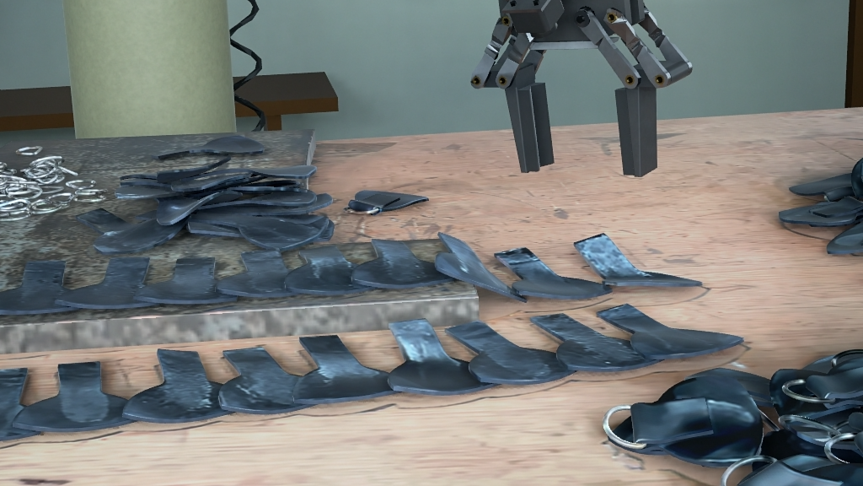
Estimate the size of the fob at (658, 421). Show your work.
Real size ≈ 6.1 cm
Opposite edges: (602, 421), (762, 421)
Size in the image = 762 - 602 = 160 px
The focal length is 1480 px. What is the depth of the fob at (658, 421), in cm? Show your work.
Depth = focal length * real size / size in the image = 1480 * 6.1 / 160 = 56.4 cm
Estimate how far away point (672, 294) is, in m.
0.769
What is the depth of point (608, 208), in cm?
94.2
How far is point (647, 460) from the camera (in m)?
0.570
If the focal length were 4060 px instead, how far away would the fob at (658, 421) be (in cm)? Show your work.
Depth = focal length * real size / size in the image = 4060 * 6.1 / 160 = 154.8 cm
